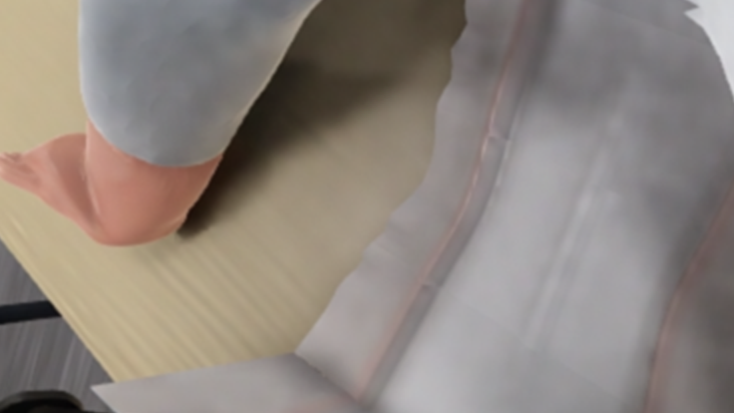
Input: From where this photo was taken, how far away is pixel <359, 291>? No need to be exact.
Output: 0.24m
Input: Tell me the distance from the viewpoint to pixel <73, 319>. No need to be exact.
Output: 0.36m
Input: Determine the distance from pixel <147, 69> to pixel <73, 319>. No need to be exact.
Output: 0.18m
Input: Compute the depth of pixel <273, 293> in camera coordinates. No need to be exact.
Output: 0.27m
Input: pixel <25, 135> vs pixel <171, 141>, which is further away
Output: pixel <25, 135>
